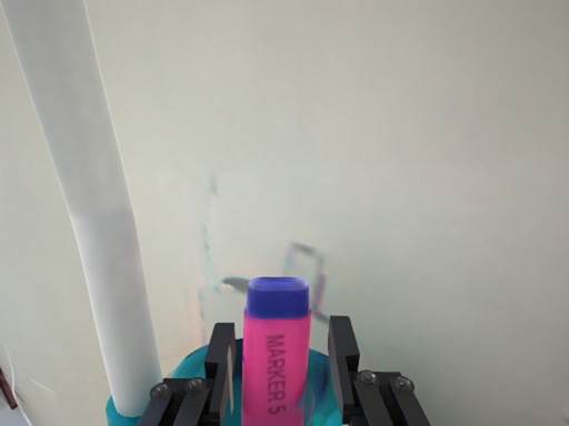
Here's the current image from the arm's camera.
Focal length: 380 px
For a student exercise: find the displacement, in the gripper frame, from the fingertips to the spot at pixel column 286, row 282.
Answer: Right: 0.2 cm, then up: 1.8 cm, then forward: 1.1 cm.
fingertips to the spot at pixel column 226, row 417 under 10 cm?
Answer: Yes.
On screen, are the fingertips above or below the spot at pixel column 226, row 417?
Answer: Above.
